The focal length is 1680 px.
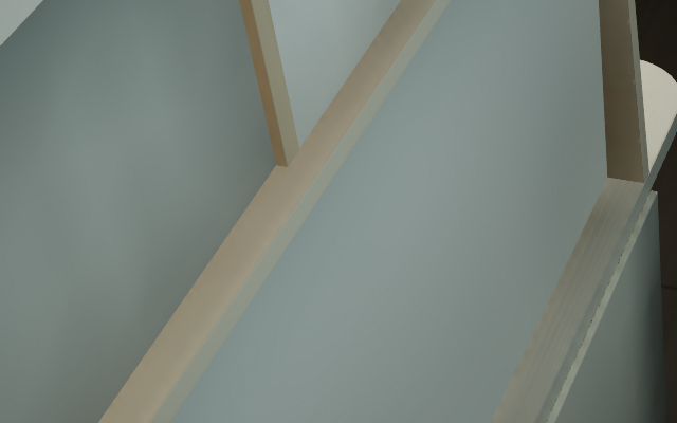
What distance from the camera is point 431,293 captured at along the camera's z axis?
0.678 m

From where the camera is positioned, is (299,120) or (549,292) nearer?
(299,120)

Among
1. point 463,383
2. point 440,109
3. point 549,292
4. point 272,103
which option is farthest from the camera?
point 549,292

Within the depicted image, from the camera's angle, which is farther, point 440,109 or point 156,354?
point 440,109

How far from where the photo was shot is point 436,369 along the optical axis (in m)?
0.698

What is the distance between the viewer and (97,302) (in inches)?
17.12

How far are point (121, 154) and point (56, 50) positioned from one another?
0.141 feet

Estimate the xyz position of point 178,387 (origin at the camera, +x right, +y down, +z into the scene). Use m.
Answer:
(-0.043, 0.047, 0.453)

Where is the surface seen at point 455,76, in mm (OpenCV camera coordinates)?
(46, -53, 662)

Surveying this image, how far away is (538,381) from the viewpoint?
0.793 metres

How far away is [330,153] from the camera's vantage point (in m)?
0.517

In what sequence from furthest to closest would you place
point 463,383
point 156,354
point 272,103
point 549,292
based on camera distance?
point 549,292
point 463,383
point 272,103
point 156,354

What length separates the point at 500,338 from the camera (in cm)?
77.2

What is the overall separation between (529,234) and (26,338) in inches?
16.22

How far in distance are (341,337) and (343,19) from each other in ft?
0.410

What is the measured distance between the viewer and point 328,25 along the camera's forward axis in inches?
20.71

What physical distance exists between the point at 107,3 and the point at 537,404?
16.51 inches

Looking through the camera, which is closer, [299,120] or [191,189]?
[191,189]

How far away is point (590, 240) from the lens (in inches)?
33.92

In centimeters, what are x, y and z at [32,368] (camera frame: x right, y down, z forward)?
(-7.5, 3.8, 41.2)

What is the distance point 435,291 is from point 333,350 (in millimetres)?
95

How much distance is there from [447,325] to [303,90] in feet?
0.694

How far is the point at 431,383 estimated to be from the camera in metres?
0.695
